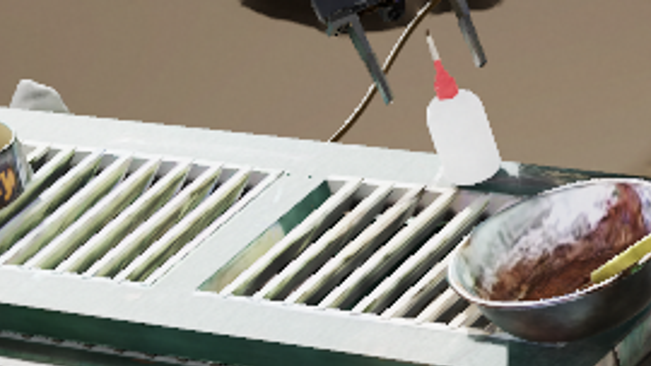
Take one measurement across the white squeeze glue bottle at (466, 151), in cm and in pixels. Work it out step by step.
Physical span ≈ 8.7 cm
Edge pixels: (449, 99), (477, 182)
Span in the image = √((477 − 449)² + (182 − 99)²) = 88 px
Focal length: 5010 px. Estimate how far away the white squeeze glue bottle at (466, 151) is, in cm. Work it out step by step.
Depth = focal length × physical span ÷ span in the image = 5010 × 8.7 ÷ 88 = 495.3 cm
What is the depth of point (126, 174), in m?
5.112
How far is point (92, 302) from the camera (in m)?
4.835
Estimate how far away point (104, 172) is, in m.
5.072
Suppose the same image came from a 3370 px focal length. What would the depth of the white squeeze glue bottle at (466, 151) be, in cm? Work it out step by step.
Depth = focal length × physical span ÷ span in the image = 3370 × 8.7 ÷ 88 = 333.2 cm
